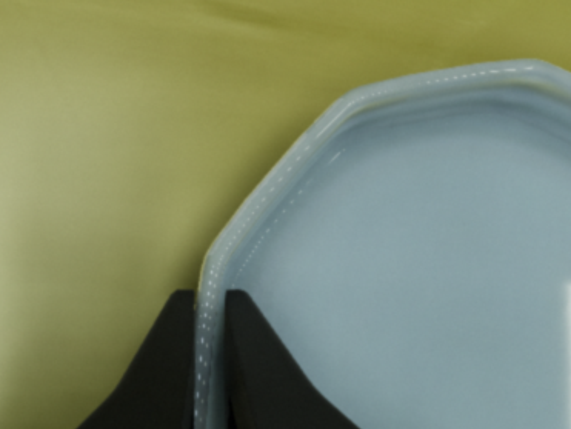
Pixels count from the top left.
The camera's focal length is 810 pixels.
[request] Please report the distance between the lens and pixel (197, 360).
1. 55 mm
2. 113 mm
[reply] 2.
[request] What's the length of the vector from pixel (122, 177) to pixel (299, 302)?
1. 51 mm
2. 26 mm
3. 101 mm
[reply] 1.
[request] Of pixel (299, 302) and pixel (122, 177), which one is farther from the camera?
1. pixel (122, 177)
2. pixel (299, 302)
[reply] 1.
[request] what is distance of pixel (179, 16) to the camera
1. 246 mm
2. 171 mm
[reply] 2.
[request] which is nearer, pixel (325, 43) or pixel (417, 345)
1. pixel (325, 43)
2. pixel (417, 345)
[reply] 2.
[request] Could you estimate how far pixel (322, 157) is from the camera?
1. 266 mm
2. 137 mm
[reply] 2.
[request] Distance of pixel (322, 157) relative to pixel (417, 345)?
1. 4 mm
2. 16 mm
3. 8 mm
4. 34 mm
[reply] 4.
